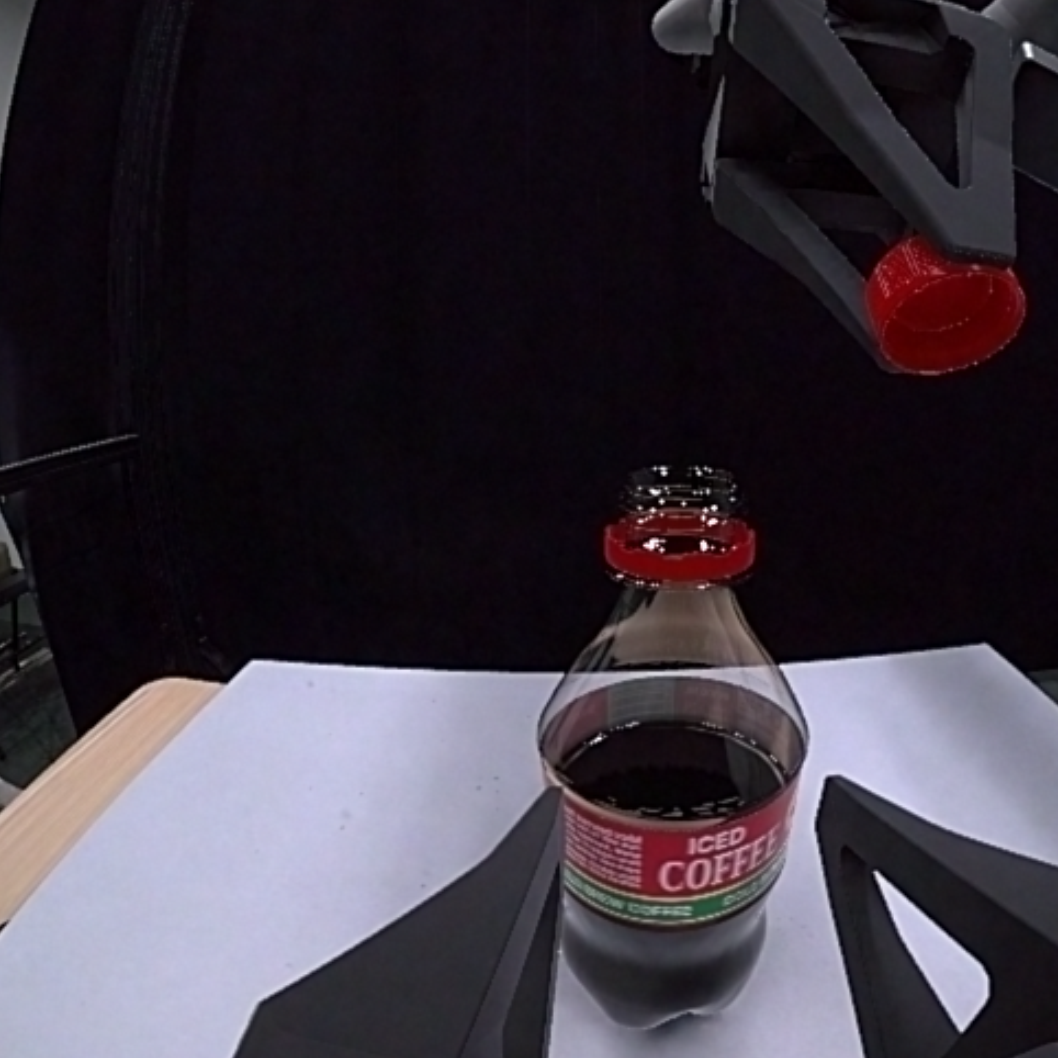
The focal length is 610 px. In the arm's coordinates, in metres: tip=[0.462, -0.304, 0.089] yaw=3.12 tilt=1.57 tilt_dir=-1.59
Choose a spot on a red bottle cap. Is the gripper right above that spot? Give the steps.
Red bottle cap: pixel (916, 297)
Where the gripper would land: (689, 871)
Error right in the picture: about 0.045 m
Error up in the picture: about 0.023 m
Picture right, in the arm's axes = (cos(yaw), sin(yaw)) = (cos(3.12), sin(3.12)) = (-1.000, 0.022)
Picture up, in the arm's axes = (-sin(yaw), cos(yaw)) = (-0.022, -1.000)
Move = error right * picture right + error up * picture up = 0.045 * (-1.000, 0.022) + 0.023 * (-0.022, -1.000) = (-0.046, -0.022) m
Target = tip + move = (0.462, -0.304) + (-0.046, -0.022) = (0.416, -0.326) m
Distance to move = sqrt((-0.046)^2 + (-0.022)^2) = 0.051 m
Lined up (within 0.02 m)? 0.051 >= 0.02, so no
